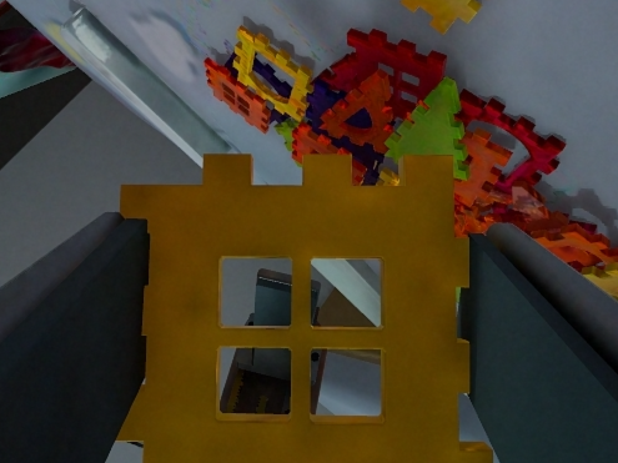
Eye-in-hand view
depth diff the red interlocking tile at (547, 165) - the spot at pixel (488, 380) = 0.166 meters
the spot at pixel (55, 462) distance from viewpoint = 0.047 meters
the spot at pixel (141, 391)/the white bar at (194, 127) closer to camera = the spot at pixel (141, 391)
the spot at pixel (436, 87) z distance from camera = 0.224 meters
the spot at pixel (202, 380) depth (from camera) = 0.072 meters
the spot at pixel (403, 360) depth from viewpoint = 0.073 meters
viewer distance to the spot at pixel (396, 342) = 0.073 meters
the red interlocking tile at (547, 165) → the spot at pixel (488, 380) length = 0.189 meters
